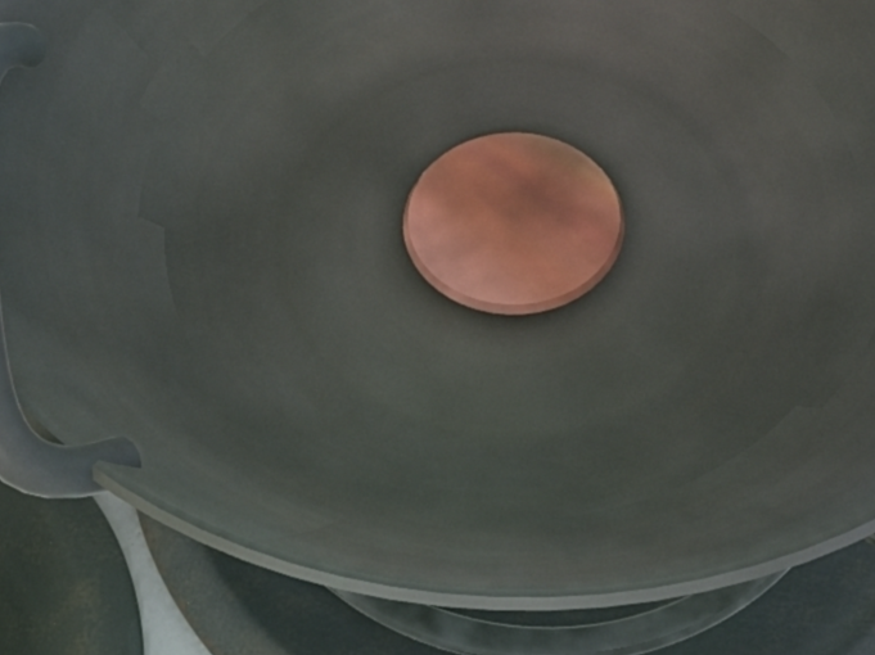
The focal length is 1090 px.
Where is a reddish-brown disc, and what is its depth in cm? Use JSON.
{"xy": [518, 256], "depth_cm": 29.7}
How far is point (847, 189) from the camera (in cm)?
29.3
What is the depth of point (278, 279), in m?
0.305
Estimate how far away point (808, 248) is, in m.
0.294
